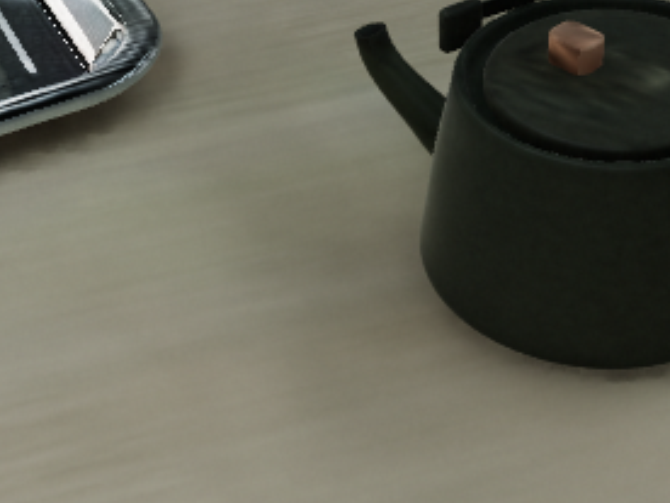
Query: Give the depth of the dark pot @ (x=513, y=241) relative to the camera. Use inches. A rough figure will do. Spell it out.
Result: Thirteen inches
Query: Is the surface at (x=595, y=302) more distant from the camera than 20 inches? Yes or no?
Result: No
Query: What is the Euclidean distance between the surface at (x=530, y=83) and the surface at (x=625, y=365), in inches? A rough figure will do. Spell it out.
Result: Three inches
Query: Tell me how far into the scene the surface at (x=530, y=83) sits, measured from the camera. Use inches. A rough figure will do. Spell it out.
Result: Thirteen inches
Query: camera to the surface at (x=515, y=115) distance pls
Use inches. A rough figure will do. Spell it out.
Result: Thirteen inches
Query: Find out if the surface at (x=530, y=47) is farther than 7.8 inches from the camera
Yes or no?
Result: Yes
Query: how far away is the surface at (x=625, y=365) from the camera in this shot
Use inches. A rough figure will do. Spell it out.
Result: Thirteen inches
